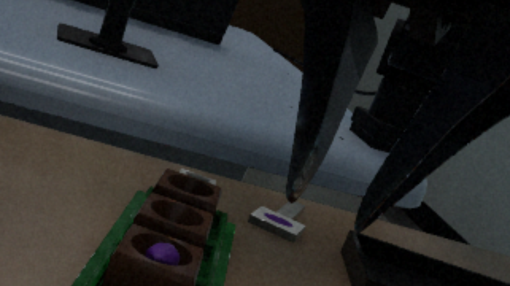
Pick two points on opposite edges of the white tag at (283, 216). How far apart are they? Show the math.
Actual size ≈ 2.8 cm
Edge pixels: (260, 206), (304, 226)
Apparent size = sqrt((304 - 260)^2 + (226 - 206)^2) = 48 px
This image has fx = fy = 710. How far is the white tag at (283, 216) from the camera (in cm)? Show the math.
Distance from the camera = focal length * actual size / apparent size = 710 * 2.8 / 48 = 41.4 cm
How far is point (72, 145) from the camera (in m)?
0.421
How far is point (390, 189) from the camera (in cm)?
22.8
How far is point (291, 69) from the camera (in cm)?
109.9
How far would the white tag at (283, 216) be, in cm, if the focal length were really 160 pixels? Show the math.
Distance from the camera = focal length * actual size / apparent size = 160 * 2.8 / 48 = 9.3 cm
